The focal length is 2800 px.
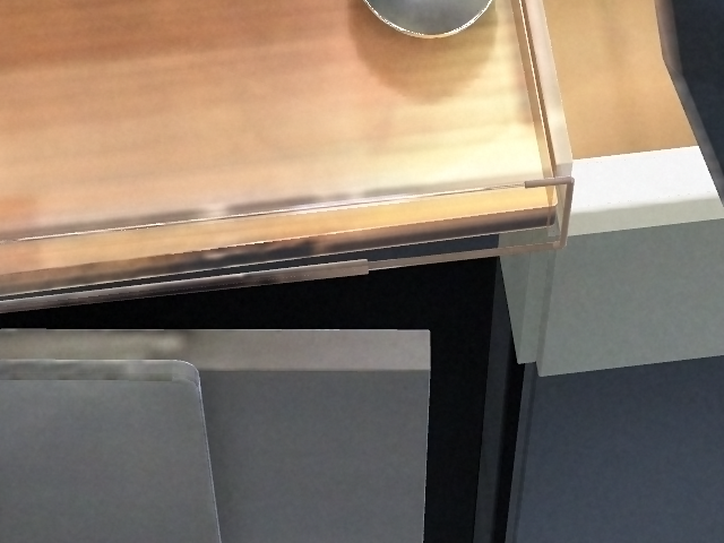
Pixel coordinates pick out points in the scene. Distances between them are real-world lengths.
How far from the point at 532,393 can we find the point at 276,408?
10.1cm

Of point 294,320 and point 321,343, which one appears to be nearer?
point 321,343

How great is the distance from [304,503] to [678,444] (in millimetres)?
120

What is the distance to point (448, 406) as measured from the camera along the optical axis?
753 millimetres

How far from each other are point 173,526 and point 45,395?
76 mm

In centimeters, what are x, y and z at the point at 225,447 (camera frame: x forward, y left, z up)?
(61.5, 3.0, -3.9)

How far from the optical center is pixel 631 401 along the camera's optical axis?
690 mm

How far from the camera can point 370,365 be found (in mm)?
580

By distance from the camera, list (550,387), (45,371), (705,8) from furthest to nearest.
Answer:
(550,387), (45,371), (705,8)

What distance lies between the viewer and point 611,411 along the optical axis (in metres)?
0.69

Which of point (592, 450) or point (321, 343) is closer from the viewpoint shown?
point (321, 343)

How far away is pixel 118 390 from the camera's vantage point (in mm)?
577

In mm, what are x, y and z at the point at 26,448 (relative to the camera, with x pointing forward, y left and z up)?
(604, 72, -38)

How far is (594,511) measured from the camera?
753 millimetres

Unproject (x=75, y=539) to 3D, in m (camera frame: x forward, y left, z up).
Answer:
(0.651, 0.067, -0.062)

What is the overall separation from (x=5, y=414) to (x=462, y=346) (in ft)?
0.55

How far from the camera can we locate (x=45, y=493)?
2.055ft

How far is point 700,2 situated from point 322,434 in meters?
0.50

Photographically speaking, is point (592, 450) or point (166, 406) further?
point (592, 450)

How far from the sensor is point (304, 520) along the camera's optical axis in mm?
654

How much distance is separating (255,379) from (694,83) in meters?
0.47

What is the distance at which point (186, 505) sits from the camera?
2.074 feet

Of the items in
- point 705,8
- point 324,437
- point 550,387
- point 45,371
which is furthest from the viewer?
point 550,387
